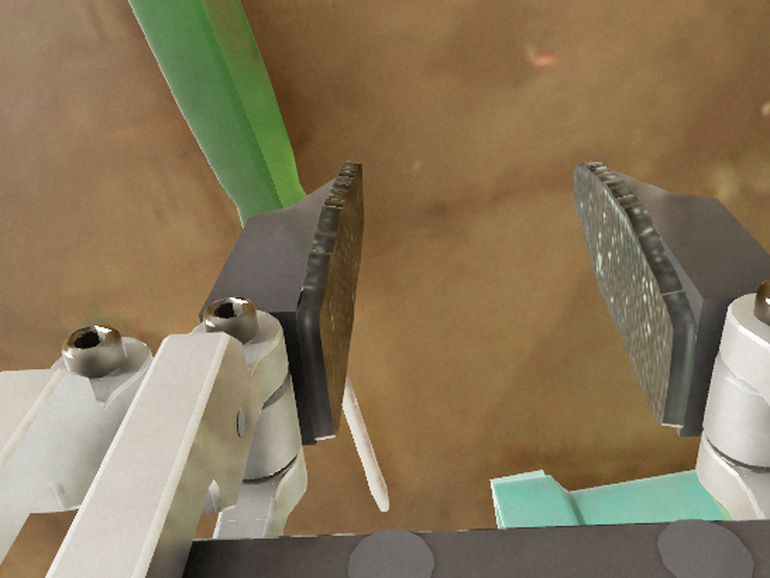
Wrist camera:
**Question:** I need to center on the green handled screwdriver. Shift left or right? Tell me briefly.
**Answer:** The green handled screwdriver? left.

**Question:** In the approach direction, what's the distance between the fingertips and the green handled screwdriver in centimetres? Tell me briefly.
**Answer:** Something like 3.7 centimetres.

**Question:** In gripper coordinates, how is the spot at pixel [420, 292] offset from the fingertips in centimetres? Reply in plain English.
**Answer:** Roughly 0.8 centimetres to the left, 6.1 centimetres down and 5.8 centimetres forward.

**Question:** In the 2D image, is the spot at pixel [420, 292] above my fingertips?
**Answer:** No.

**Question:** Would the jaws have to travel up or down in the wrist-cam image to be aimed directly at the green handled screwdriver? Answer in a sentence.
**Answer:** Move the hand up.

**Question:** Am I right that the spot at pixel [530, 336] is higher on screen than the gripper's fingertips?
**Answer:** No.

